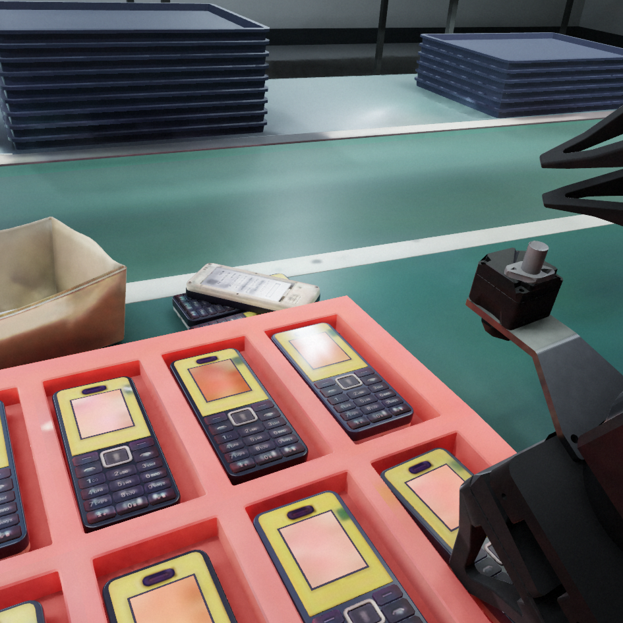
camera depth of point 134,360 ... 43.0 cm
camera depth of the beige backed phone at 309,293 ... 57.3 cm
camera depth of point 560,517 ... 21.9 cm
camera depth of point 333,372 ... 43.0 cm
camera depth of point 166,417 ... 38.9 cm
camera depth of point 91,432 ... 36.7 cm
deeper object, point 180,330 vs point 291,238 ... point 291,238
